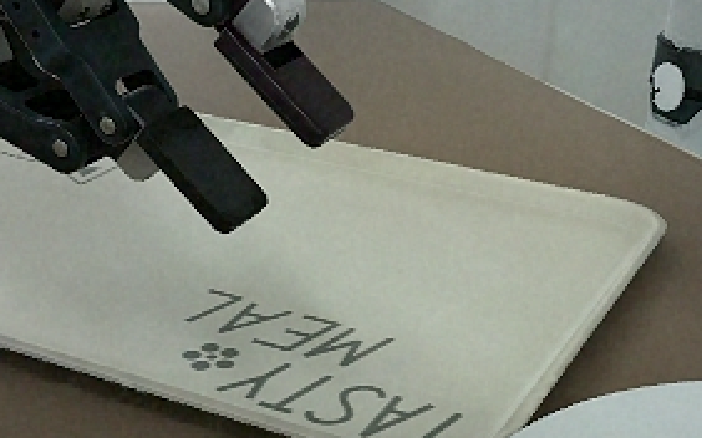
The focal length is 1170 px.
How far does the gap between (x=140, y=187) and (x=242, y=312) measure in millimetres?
146

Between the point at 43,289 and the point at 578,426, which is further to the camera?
the point at 43,289

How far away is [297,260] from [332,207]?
0.221ft

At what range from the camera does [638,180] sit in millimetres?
630

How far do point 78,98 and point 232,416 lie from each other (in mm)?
104

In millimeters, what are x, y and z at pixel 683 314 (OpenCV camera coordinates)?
(135, 39, 468)

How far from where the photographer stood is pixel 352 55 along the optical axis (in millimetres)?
870

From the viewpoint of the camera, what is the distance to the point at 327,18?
39.23 inches

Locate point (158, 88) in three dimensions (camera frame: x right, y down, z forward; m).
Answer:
(-0.055, -0.038, 0.343)

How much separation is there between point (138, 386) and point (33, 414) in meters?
0.04

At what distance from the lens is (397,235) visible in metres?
0.53

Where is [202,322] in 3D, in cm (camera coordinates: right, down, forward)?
(-5.4, 3.8, 43.2)

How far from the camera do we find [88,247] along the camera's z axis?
1.618ft

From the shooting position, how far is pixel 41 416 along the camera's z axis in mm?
371

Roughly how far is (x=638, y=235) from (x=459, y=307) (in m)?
0.12

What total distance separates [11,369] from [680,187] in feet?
1.23

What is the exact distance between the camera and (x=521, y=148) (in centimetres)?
67.4

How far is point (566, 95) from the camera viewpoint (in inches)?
31.47

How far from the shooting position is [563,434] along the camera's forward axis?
0.32m
